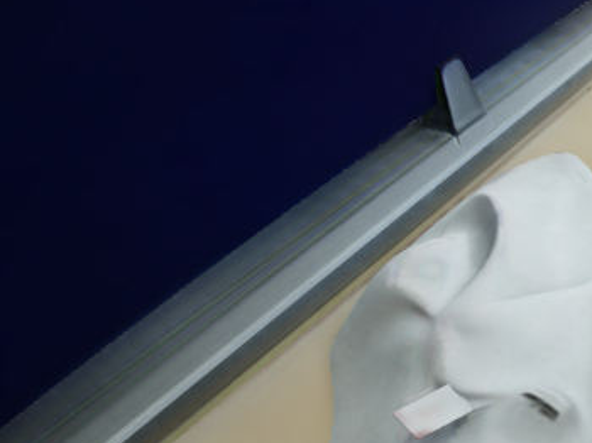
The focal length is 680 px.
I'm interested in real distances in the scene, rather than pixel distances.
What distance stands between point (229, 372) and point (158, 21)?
29.7 cm

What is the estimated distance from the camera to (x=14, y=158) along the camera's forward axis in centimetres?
43.0

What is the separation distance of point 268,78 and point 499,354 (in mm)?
287

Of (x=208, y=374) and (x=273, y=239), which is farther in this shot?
(x=273, y=239)

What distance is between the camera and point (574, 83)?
31.52 inches

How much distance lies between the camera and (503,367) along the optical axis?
38.0 cm

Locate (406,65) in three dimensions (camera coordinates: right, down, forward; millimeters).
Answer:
(104, -151, 632)

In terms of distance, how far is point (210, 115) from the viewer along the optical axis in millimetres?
517

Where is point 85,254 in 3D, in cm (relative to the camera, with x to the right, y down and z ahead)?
(-15.6, 2.5, 48.4)

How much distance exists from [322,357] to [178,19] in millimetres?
294

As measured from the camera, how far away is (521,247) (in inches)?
17.38

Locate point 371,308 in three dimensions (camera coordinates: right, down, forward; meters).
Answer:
(0.057, 0.067, 0.515)

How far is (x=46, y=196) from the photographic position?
45.3 cm

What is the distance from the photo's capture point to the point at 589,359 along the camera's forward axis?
14.88 inches

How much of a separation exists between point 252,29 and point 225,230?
0.538 ft

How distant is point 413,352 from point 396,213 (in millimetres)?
215

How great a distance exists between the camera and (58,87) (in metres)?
0.434

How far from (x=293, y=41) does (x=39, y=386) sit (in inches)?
13.34

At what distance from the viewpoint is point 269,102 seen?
0.547m
